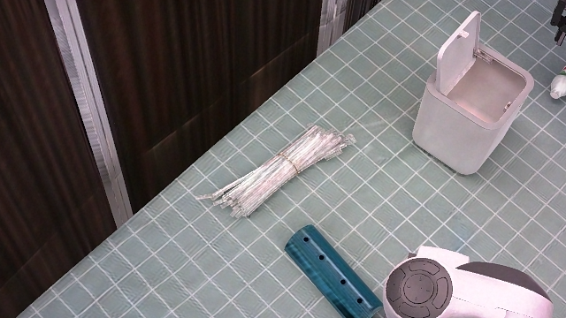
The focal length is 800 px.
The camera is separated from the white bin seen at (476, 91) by 4.6 feet.
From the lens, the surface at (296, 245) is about 4.2 feet away.
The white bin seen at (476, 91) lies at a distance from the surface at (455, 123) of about 0.5 feet.
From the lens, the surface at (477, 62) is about 4.4 feet away.
